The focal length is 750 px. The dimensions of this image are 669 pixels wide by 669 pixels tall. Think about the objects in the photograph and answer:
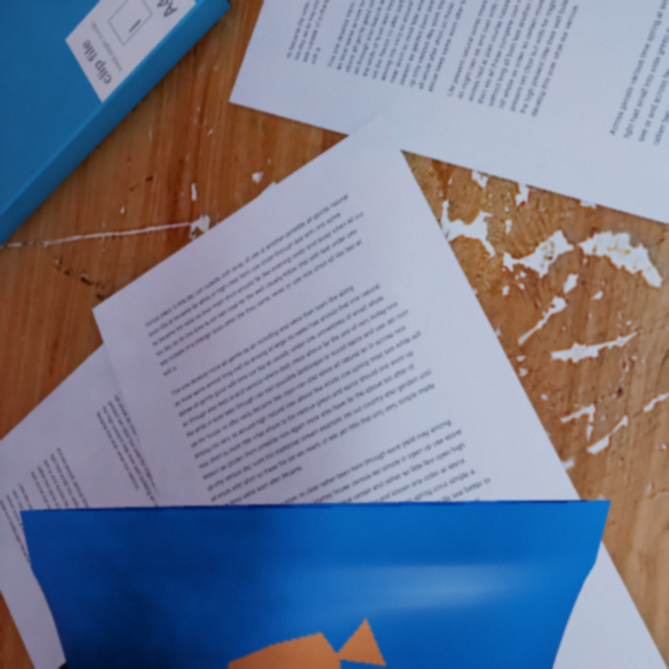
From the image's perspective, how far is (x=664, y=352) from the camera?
32.7 cm

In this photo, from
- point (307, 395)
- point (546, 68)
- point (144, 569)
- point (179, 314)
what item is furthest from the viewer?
point (179, 314)

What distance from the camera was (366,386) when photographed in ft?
1.24

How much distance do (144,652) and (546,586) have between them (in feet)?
0.15

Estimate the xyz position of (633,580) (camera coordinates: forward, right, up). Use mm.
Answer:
(325, 129, -106)

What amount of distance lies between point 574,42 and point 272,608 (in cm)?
33.8

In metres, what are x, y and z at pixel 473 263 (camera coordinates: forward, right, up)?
(0.366, 0.068, 0.035)

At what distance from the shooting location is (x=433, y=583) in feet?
0.27

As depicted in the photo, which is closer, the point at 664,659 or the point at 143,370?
the point at 664,659

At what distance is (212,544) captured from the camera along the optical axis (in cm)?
8.2

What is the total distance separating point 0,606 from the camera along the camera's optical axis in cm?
47.5

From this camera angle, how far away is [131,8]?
0.44 meters

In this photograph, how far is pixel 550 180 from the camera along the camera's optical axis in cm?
35.1

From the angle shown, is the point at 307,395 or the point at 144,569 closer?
the point at 144,569

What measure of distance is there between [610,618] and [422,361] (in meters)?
0.14

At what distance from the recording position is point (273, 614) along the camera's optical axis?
0.271 ft

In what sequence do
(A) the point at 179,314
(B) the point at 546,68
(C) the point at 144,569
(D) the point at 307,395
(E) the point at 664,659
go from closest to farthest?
(C) the point at 144,569
(E) the point at 664,659
(B) the point at 546,68
(D) the point at 307,395
(A) the point at 179,314

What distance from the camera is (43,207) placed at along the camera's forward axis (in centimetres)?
48.9

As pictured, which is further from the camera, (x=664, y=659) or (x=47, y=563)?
(x=664, y=659)

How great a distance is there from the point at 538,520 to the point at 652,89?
311 mm

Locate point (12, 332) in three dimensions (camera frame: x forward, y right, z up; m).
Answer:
(0.491, -0.210, 0.001)

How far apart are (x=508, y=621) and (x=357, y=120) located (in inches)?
13.59

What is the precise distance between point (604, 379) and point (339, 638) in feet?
0.92
